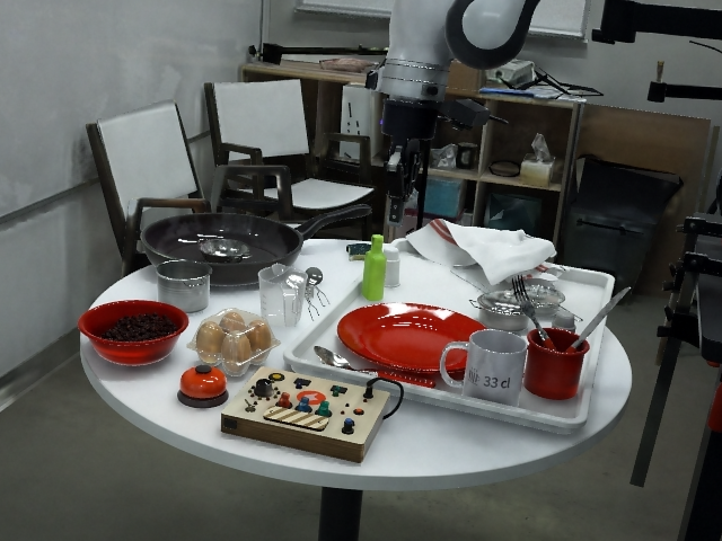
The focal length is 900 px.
What's the z-distance of the spot at pixel (692, 282) from the camera?
=> 1.25 m.
Which one is closer up, the red bowl at (148, 349) or the armchair at (254, 149)?
=> The red bowl.
Need depth of the red plate at (398, 345) from the camera.
=> 1.45 m.
Is the red mug at (564, 380) less than 2 m from the camera?
=> Yes.
The wooden busy board at (289, 408) and the spot at pixel (190, 477): which of them is farther from the lens?
=> The spot at pixel (190, 477).
The white towel at (501, 248): how much farther than the eggs at (245, 338)?
=> 0.45 m.
